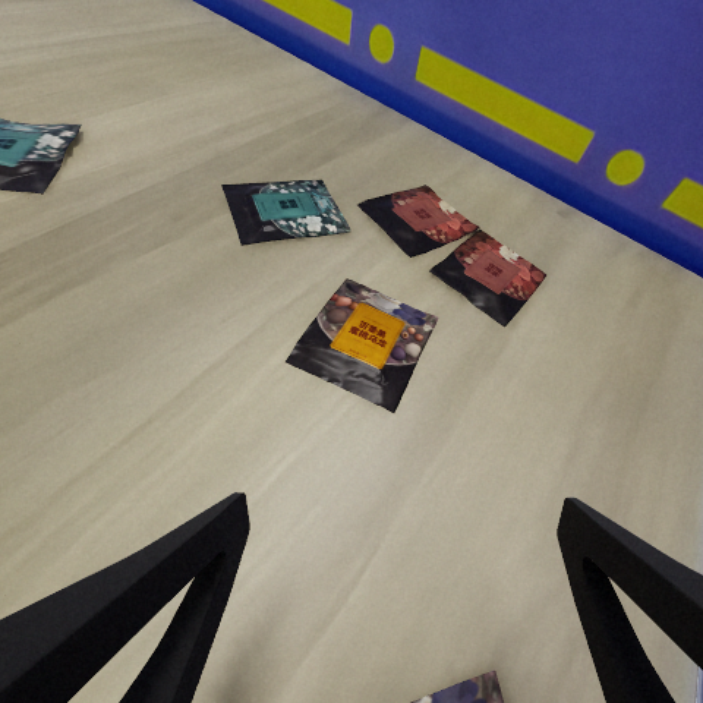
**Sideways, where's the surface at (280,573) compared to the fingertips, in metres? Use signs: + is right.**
-0.060

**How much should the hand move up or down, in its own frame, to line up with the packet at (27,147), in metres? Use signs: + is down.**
-0.123

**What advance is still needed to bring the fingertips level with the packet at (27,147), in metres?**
0.254

